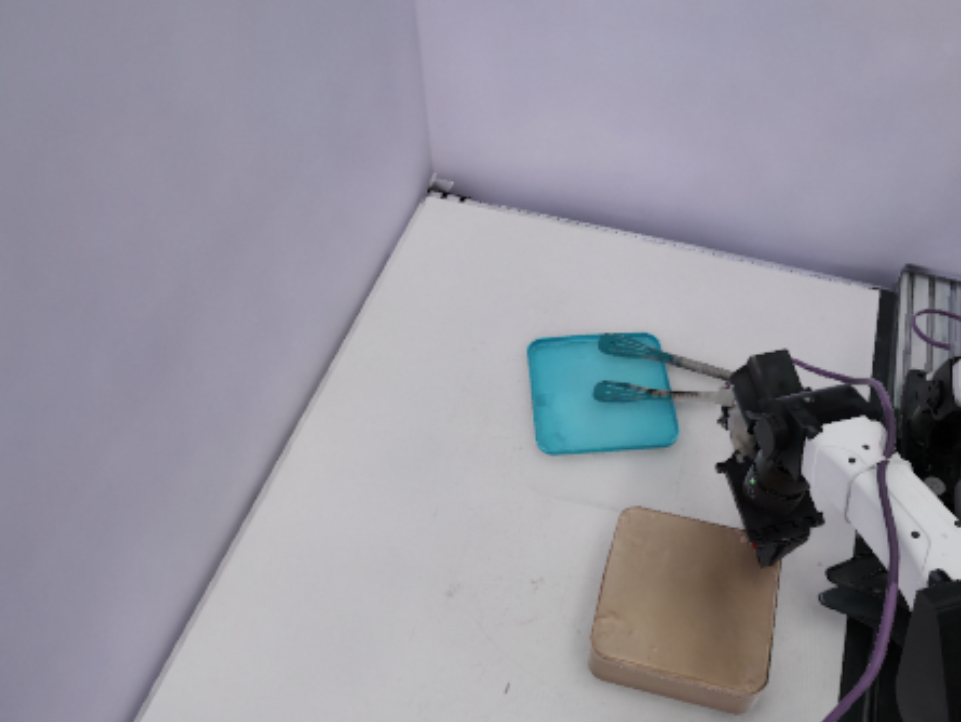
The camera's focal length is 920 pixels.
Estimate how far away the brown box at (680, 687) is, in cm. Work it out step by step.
Actual span ≈ 17.5 cm
Endpoints: (587, 662), (751, 706)
Span in the image = sqrt((751 - 587)^2 + (706 - 662)^2) = 170 px
Distance = focal length * actual span / span in the image = 920 * 17.5 / 170 = 94.7 cm
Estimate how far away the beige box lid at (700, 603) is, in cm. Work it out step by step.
Actual span ≈ 18.8 cm
Endpoints: (600, 581), (774, 620)
Span in the image = sqrt((774 - 600)^2 + (620 - 581)^2) = 178 px
Distance = focal length * actual span / span in the image = 920 * 18.8 / 178 = 97.2 cm
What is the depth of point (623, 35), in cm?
121.0
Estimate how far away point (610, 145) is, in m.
1.355
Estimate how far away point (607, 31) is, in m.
1.211
